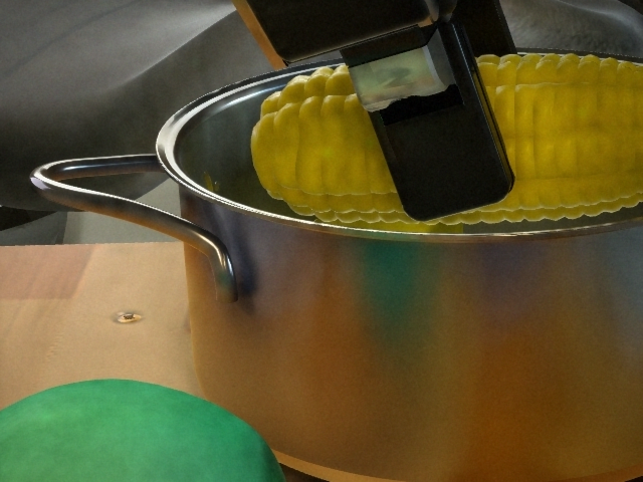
Give me the difference in range between the spot at pixel column 78, row 285 and the spot at pixel column 355, row 430, the first being farther.
Options: 0.079 metres | 0.130 metres
0.130 metres
Estimate how far from the lens the spot at pixel column 355, row 344 is.
Options: 1.148 metres | 0.519 metres | 0.772 metres | 0.349 metres
0.349 metres
How far away does the spot at pixel column 103, row 384 sit from the point where this was shot?
Options: 0.580 metres | 0.273 metres
0.273 metres
Is the spot at pixel column 52, row 39 or the spot at pixel column 611, row 258 the nearer one?
Options: the spot at pixel column 611, row 258 | the spot at pixel column 52, row 39
the spot at pixel column 611, row 258
